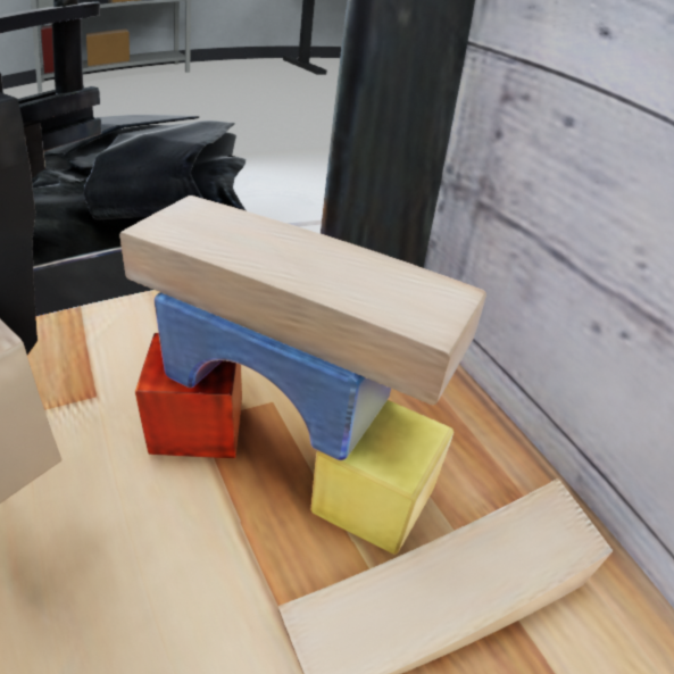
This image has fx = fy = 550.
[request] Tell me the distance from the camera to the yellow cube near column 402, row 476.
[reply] The yellow cube near column 402, row 476 has a depth from the camera of 5.3in.
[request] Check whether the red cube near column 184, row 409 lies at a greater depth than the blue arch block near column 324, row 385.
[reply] Yes.
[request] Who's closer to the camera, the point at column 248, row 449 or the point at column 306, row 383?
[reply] Between the point at column 248, row 449 and the point at column 306, row 383, the one closer to the camera is the point at column 306, row 383.
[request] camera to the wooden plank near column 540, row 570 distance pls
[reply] The wooden plank near column 540, row 570 has a depth from the camera of 5.1in.
